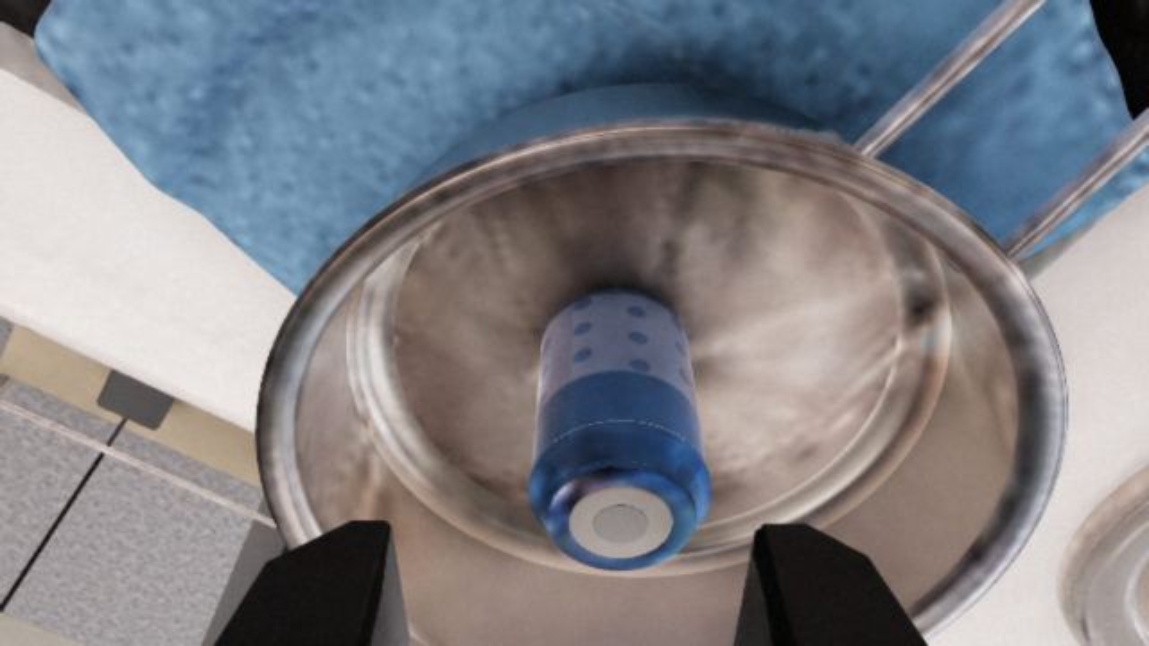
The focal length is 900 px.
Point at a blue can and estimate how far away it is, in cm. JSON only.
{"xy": [593, 426], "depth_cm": 10.2}
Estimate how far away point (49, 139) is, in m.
0.129
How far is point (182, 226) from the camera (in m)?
0.137
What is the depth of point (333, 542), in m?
0.091
